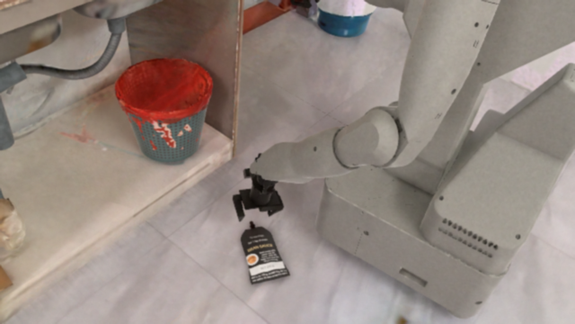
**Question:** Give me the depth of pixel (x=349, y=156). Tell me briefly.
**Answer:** About 1.00 metres from the camera.

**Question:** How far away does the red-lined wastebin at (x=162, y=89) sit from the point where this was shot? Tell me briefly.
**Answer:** I'd say 1.62 metres.

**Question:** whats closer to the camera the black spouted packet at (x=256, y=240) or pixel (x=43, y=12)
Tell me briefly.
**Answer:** Pixel (x=43, y=12) is closer to the camera.

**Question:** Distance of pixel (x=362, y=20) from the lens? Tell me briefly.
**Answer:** Maybe 2.31 metres.

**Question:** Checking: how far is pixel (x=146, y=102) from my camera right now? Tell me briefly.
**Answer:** I'd estimate 1.61 metres.

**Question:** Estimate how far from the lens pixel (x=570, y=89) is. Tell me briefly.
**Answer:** I'd say 1.04 metres.

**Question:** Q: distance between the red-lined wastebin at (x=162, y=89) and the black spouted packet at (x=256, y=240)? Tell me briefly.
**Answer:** They're about 0.57 metres apart.

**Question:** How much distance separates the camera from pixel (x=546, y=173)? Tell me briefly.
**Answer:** Estimated at 1.14 metres.

